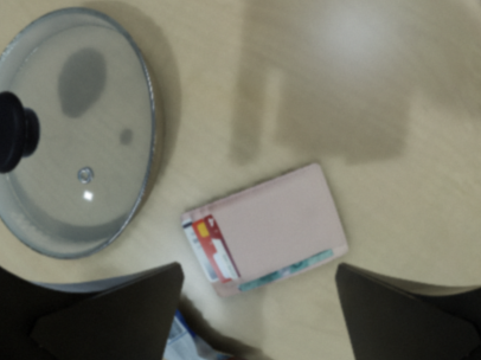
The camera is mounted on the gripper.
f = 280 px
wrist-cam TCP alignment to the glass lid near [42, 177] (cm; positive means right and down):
-15.3, -2.1
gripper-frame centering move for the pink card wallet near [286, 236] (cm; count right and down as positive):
1.8, 3.9
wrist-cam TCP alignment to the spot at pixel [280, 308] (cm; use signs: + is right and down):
1.6, 11.0
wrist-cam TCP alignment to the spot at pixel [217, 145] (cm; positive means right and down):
-3.2, -1.3
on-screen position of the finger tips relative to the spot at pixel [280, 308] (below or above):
above
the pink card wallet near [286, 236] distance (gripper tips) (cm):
7.6
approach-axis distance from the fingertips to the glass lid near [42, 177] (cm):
4.7
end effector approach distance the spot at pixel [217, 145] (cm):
10.3
